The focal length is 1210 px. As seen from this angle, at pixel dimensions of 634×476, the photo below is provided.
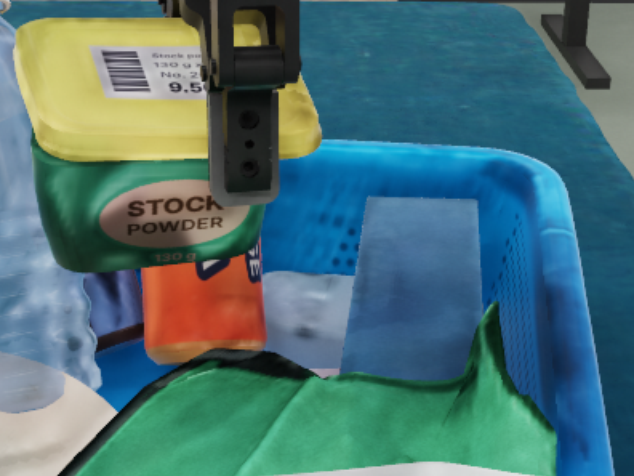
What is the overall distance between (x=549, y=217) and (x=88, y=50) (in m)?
0.199

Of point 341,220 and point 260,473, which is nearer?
point 260,473

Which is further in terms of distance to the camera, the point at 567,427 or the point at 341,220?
the point at 341,220

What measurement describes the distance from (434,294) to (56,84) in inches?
6.49

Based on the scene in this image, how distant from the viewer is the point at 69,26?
434mm

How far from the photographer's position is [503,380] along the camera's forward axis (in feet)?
1.258

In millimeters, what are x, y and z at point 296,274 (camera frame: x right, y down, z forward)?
(-9, 17, 568)

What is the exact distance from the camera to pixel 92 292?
0.523 metres

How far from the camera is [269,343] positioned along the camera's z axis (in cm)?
54.1

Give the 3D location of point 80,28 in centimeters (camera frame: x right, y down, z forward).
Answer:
(-8.3, -7.4, 43.5)

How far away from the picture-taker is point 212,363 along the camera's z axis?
0.440m

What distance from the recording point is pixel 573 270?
45.8 cm

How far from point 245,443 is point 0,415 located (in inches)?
5.26

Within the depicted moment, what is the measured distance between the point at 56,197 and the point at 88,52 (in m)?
0.058

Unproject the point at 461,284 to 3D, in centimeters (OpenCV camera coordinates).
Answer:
(5.8, 1.9, 48.0)

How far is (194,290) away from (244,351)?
0.070 m

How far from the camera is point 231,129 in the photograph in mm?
380

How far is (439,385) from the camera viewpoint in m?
0.403

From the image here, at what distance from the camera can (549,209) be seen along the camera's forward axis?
0.506 m

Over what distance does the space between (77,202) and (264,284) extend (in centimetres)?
17.5
